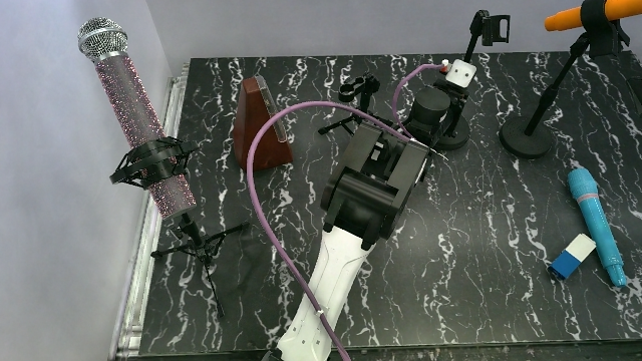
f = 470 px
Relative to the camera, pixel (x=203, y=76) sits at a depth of 111.1 centimetres.
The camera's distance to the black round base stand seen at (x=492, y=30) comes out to 78.6 centimetres.
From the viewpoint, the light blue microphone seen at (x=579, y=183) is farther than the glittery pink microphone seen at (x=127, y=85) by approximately 40.1 centimetres.
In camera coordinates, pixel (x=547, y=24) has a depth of 81.0 centimetres.
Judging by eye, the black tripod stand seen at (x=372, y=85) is 82.8 centimetres from the camera.
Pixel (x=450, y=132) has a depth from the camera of 90.0 centimetres.
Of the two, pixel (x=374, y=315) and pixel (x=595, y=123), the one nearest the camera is pixel (x=374, y=315).
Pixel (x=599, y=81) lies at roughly 110.8 centimetres from the camera.
